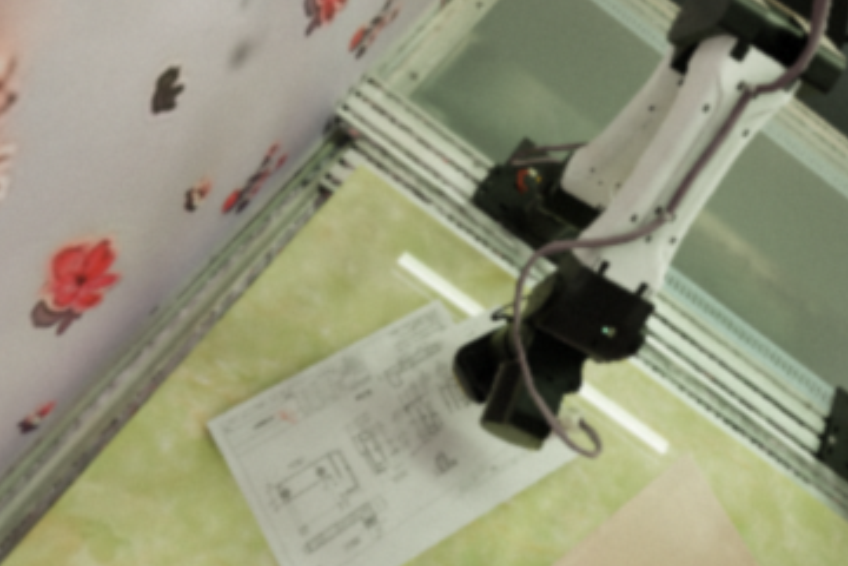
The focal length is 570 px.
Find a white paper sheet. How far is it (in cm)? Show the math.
Pixel: (272, 451)
Edges: (322, 360), (412, 528)
Size in pixels = √((412 - 322)² + (528 - 360)²) = 191 px
Real size ≈ 20.7 cm
Depth = focal length × real size / size in pixels = 570 × 20.7 / 191 = 61.8 cm
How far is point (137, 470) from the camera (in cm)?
56.1
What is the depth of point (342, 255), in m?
0.697
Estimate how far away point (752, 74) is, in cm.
37.6
